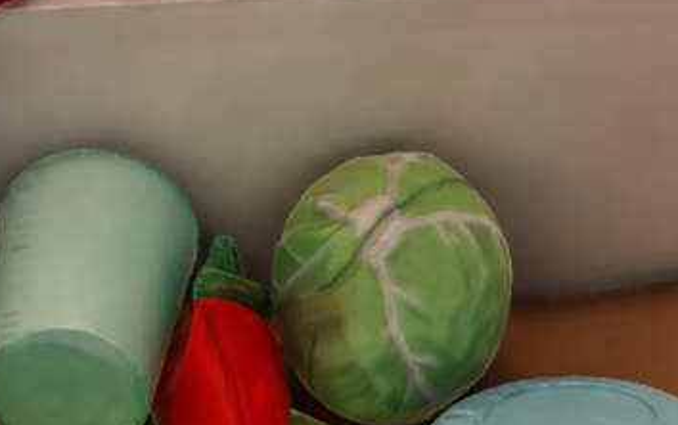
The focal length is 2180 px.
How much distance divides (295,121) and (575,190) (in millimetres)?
72

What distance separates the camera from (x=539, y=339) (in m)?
0.548

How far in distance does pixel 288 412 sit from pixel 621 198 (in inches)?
4.08

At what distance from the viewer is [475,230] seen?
501mm

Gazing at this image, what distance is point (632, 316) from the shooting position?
1.801 feet

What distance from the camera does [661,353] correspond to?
0.537m

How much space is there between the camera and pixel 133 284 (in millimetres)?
490

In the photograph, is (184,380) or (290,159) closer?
(184,380)

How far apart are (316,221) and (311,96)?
33 millimetres

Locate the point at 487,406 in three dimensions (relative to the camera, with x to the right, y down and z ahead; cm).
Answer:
(3.3, 4.3, 47.9)

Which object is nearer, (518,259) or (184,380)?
(184,380)

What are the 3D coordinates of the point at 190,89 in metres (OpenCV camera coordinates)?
(-0.035, -0.029, 0.514)

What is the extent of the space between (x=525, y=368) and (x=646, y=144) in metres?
0.063

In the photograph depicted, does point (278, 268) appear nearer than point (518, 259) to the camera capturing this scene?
Yes

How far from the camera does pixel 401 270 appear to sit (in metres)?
0.490

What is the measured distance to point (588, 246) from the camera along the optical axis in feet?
1.802

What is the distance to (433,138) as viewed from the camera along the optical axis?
52.6 centimetres
